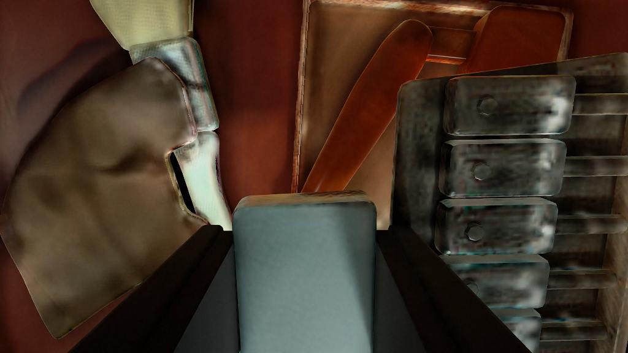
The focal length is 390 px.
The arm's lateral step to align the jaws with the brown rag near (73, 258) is 3.6 inches left.
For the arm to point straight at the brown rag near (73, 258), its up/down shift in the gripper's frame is 1.0 inches down.
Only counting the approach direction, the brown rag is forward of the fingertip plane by 2.9 inches.
